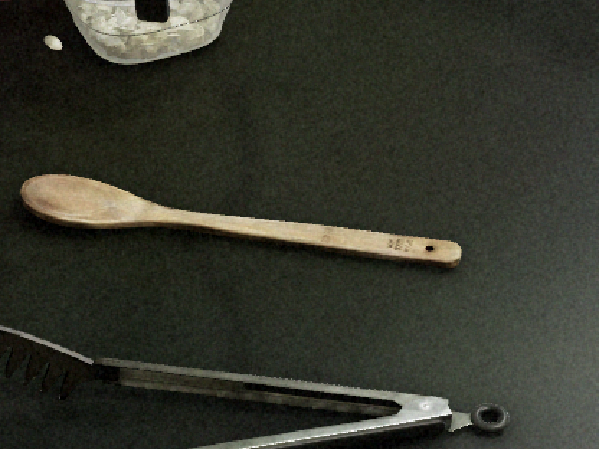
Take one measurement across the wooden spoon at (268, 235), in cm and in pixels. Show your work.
True span ≈ 29.7 cm
Edge pixels: (20, 192), (450, 267)
Span in pixels = √((450 − 20)² + (267 − 192)²) = 436 px
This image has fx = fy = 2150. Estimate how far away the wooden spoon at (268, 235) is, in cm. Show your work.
Depth = focal length × true span / span in pixels = 2150 × 29.7 / 436 = 146.5 cm
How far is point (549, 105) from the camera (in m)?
1.56
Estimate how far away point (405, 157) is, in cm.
151.7
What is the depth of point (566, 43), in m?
1.62
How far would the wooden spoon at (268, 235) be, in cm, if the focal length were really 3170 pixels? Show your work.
Depth = focal length × true span / span in pixels = 3170 × 29.7 / 436 = 215.9 cm
